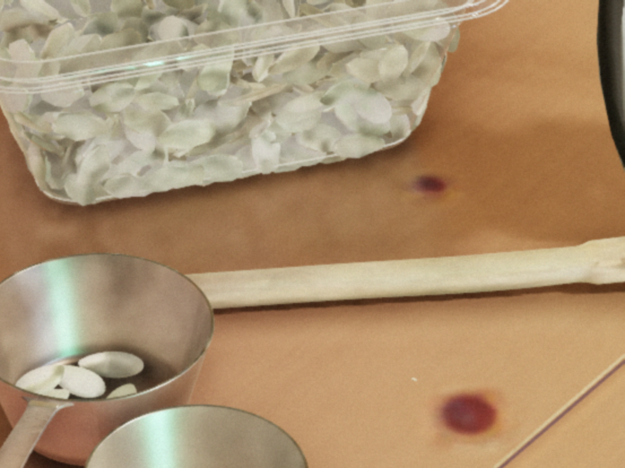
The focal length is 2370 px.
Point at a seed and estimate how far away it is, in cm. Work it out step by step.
Location: (80, 386)
Opposite edges: (62, 378), (104, 386)
Span in pixels = √((104 − 62)² + (386 − 378)²) = 43 px
True span ≈ 1.3 cm
Distance from the camera = focal length × true span / span in pixels = 2370 × 1.3 / 43 = 71.7 cm
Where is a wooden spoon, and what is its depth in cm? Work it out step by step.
Location: (557, 269)
Opposite edges: (404, 260), (408, 295)
Span in pixels = √((408 − 404)² + (295 − 260)²) = 35 px
True span ≈ 1.1 cm
Distance from the camera = focal length × true span / span in pixels = 2370 × 1.1 / 35 = 74.5 cm
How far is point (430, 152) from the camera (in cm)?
82.2
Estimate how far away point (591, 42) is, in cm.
88.1
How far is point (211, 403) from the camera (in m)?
0.712
